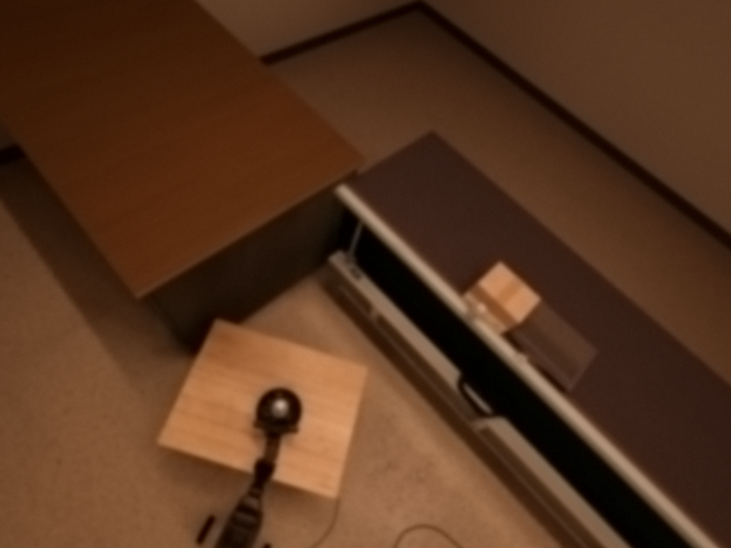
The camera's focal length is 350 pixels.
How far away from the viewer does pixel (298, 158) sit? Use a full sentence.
The distance from the camera to pixel (298, 158) is 1.63 m.
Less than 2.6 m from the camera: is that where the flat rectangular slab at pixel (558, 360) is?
yep
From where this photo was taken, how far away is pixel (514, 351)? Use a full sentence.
The estimated depth of pixel (514, 351) from the camera is 1.55 m.
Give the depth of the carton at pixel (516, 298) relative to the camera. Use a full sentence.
The distance between the lens and the carton at pixel (516, 298) is 1.51 m.
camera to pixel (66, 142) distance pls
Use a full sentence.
The camera sees pixel (66, 142) at a depth of 1.38 m.
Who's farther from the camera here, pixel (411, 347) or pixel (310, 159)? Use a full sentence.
In terms of distance to the camera, between pixel (411, 347) and pixel (310, 159) the larger belongs to pixel (411, 347).
